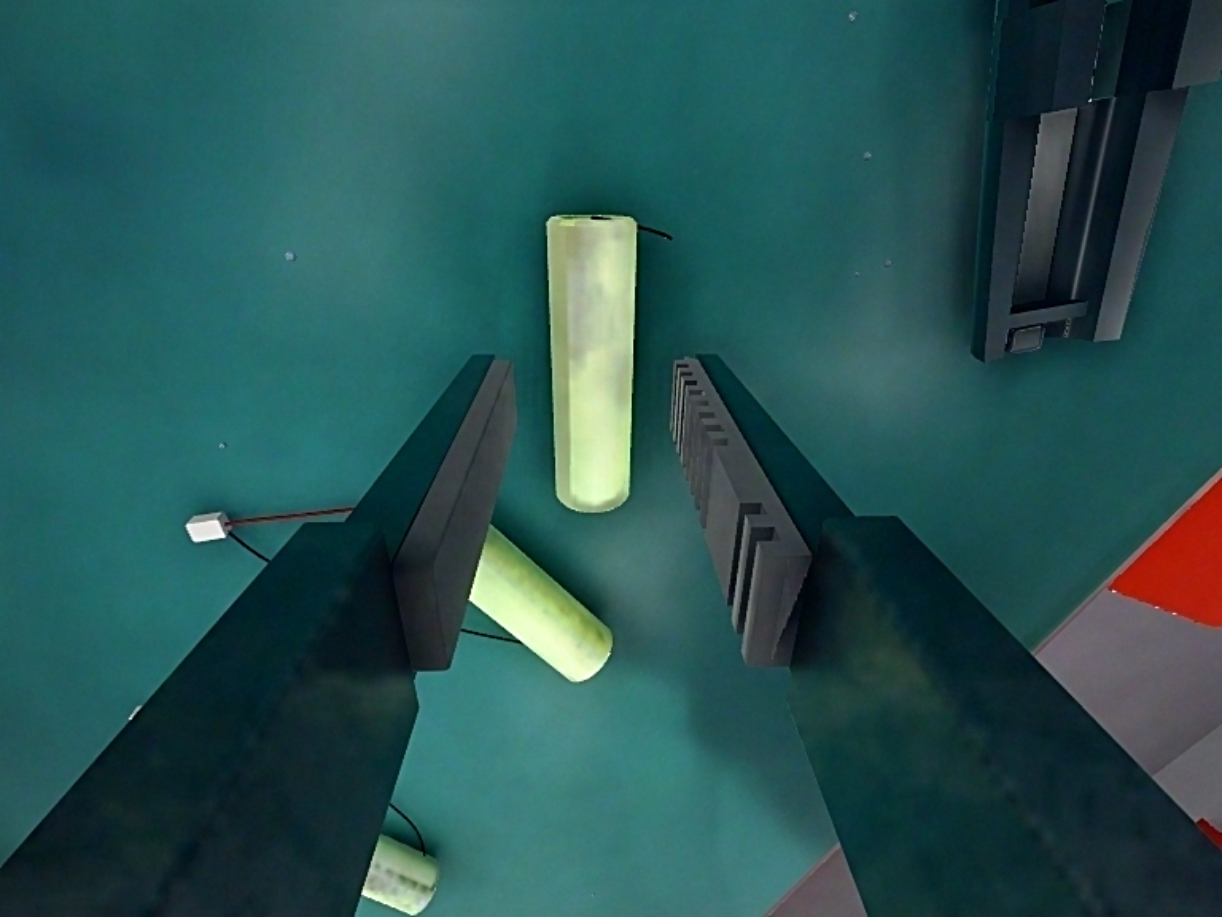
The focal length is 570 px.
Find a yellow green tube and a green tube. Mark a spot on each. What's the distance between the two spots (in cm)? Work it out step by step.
Yellow green tube: pixel (575, 261), depth ~ 8.8 cm
Green tube: pixel (395, 862), depth ~ 16.7 cm
Gap in the image plane ~ 15.8 cm
Depth gap = 16.7 - 8.8 = 7.9 cm
Distance = sqrt(gap in the image plane**2 + depth gap**2) = sqrt(15.8**2 + 7.9**2) = 17.7 cm
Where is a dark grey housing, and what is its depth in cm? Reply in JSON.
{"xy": [1073, 174], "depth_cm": 9.2}
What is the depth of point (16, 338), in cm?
10.4
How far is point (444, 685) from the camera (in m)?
0.147
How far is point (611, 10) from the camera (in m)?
0.086
